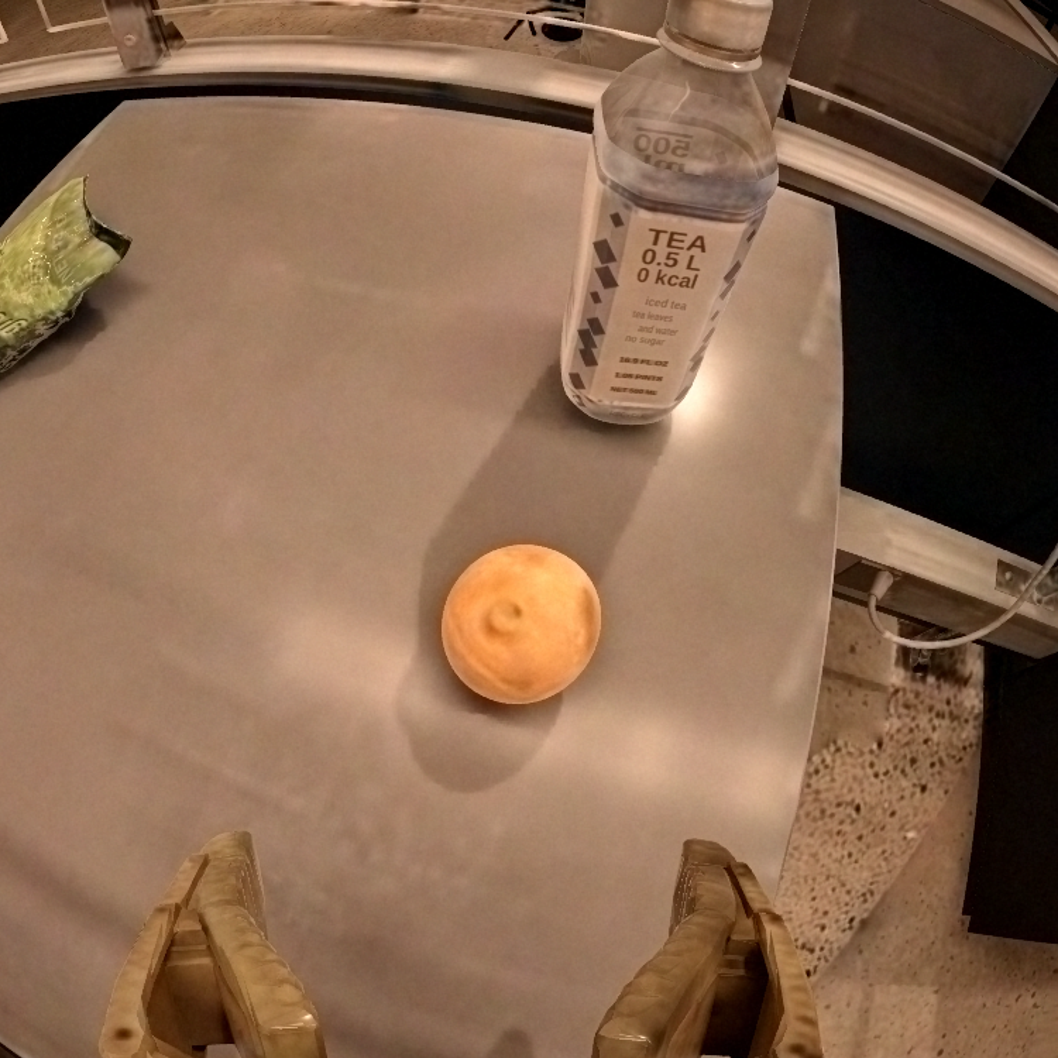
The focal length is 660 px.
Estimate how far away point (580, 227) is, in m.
0.236
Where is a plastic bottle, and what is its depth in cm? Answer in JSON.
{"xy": [643, 212], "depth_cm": 18.5}
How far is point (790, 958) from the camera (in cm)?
8.6
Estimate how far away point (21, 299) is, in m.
0.295
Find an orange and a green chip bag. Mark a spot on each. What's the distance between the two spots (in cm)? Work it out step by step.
Orange: pixel (495, 624), depth ≈ 21.1 cm
Green chip bag: pixel (57, 240), depth ≈ 31.1 cm
Difference in the image plane ≈ 33.1 cm
Depth difference = 31.1 − 21.1 = 10.0 cm
Distance = √(difference in the image plane² + depth difference²) = √(33.1² + 10.0²) = 34.6 cm
